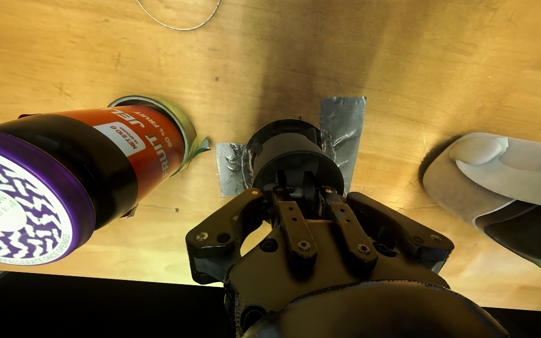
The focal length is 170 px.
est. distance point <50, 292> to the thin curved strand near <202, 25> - 29 inches
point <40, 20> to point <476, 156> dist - 16 inches
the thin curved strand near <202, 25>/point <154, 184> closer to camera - point <154, 184>
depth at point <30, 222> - 3 inches
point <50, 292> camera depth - 17 inches
